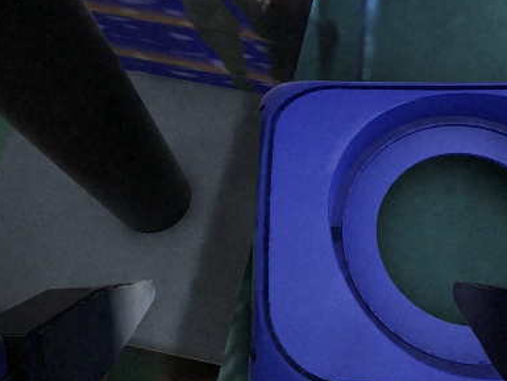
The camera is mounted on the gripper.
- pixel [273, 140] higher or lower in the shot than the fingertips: higher
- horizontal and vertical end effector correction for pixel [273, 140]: left: 0.6 inches; up: 1.8 inches
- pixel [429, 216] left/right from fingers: right: 2.7 inches
